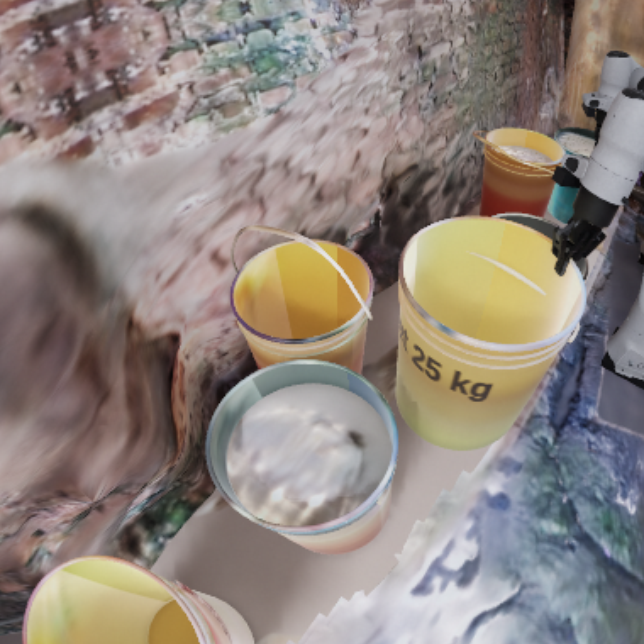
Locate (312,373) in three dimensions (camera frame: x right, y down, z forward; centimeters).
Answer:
(-1.7, 9.6, 76.6)

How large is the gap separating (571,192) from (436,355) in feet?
4.140

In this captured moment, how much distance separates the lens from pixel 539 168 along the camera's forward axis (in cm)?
116.2

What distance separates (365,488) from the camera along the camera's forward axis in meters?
0.644

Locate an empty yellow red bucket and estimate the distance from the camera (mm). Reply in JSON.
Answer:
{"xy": [309, 312], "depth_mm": 1132}

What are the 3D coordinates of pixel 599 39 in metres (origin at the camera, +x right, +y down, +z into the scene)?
(1.363, -1.320, 1.347)

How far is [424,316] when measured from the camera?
0.573 metres

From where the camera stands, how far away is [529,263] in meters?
0.729

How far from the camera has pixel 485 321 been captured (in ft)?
2.983

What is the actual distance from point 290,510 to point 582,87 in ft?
7.461

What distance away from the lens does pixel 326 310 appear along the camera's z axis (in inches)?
43.95

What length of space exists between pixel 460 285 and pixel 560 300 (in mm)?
232

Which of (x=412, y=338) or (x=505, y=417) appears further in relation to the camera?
(x=505, y=417)

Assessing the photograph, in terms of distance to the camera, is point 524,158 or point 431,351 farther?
point 524,158

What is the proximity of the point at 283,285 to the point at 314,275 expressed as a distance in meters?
0.082

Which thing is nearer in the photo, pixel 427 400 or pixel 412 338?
pixel 412 338

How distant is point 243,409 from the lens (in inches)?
29.59

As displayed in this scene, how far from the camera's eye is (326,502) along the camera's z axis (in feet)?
2.068
